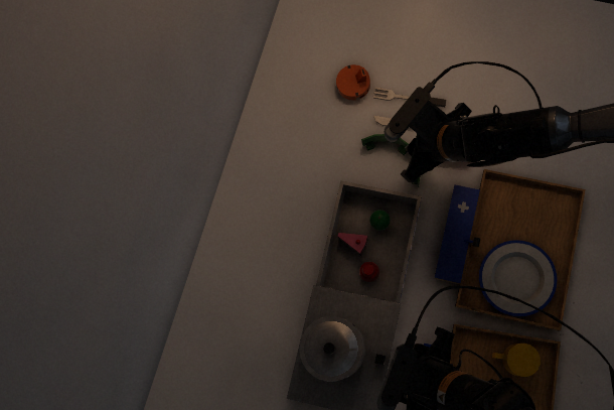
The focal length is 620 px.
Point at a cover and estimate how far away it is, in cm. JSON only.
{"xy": [334, 356], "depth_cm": 89.9}
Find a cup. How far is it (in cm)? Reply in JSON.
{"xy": [523, 355], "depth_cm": 94.2}
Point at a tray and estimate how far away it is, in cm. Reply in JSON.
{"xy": [557, 229], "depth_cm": 102.3}
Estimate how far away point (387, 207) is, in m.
1.048
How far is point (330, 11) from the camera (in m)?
1.140
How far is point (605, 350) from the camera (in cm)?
98.1
